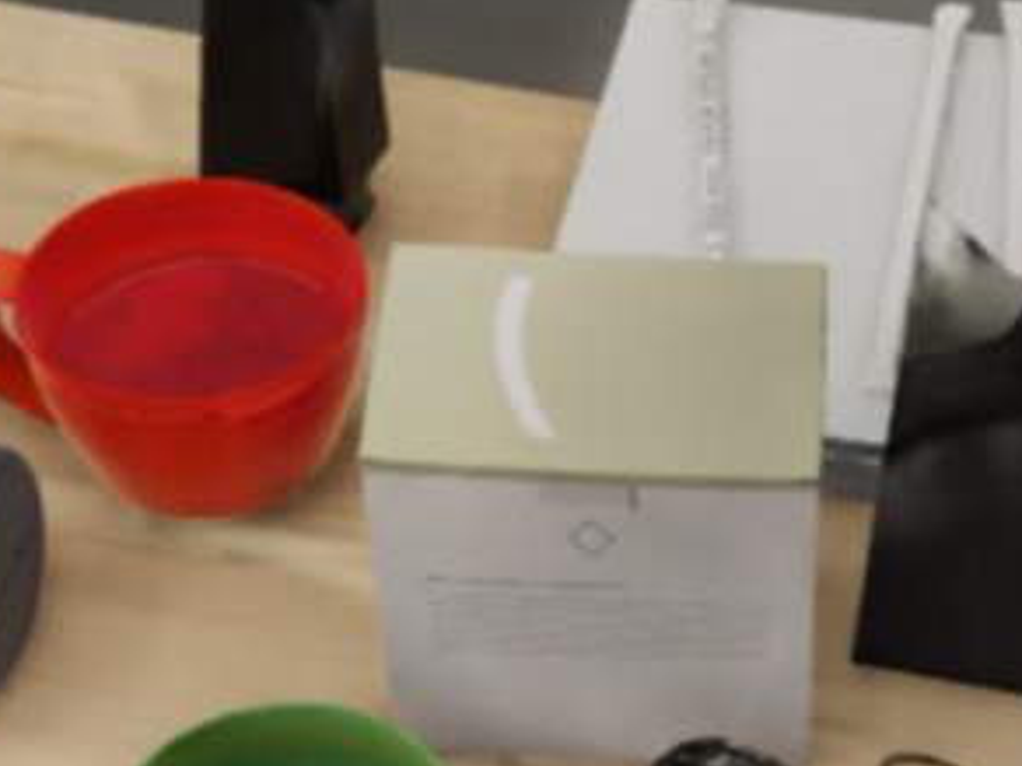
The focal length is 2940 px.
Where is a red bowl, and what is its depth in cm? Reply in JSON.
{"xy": [148, 299], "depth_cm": 121.1}
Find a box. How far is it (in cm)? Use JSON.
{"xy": [568, 596], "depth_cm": 104.3}
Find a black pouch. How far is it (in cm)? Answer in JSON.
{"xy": [971, 526], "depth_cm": 113.2}
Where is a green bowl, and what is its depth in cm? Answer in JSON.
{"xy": [344, 746], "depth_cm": 104.6}
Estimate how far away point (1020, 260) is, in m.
1.223
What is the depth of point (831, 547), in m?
1.190
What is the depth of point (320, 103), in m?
1.220
